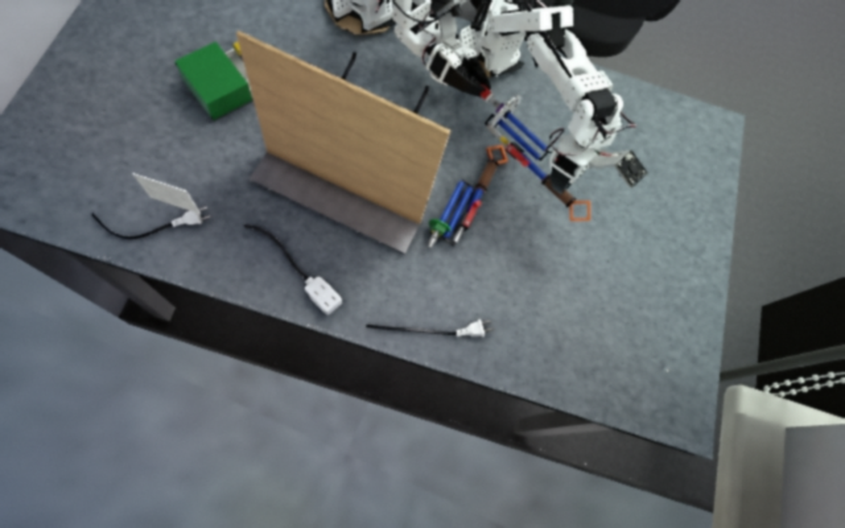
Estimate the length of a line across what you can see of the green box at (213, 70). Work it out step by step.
Actual size ≈ 10.3 cm
Edge pixels: (202, 47), (233, 110)
Size in pixels = √((233 - 202)² + (110 - 47)²) = 70 px
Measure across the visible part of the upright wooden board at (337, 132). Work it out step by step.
Actual size ≈ 25.9 cm
Edge pixels: (250, 92), (434, 178)
Size in pixels = √((434 - 250)² + (178 - 92)²) = 203 px
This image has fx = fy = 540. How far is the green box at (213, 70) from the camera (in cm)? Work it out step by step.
Distance from the camera = focal length × actual size / size in pixels = 540 × 10.3 / 70 = 79.5 cm
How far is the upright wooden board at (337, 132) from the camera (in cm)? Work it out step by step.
Distance from the camera = focal length × actual size / size in pixels = 540 × 25.9 / 203 = 68.9 cm
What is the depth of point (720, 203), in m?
0.92
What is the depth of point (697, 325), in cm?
84.1
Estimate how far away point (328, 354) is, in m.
1.49
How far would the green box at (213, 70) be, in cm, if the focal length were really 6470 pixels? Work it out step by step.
Distance from the camera = focal length × actual size / size in pixels = 6470 × 10.3 / 70 = 952.0 cm
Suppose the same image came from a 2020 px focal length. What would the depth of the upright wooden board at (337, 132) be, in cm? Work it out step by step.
Distance from the camera = focal length × actual size / size in pixels = 2020 × 25.9 / 203 = 257.7 cm
